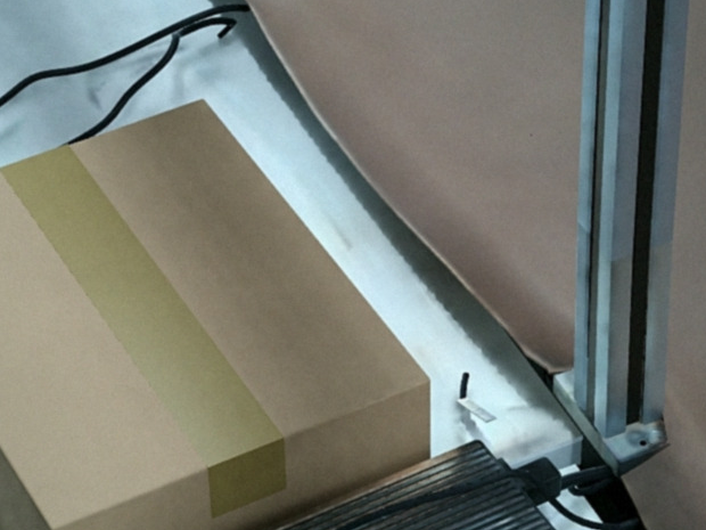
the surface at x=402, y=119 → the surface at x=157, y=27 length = 0.7 ft
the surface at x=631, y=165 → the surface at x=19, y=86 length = 1.9 ft
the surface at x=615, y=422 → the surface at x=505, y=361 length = 0.4 ft
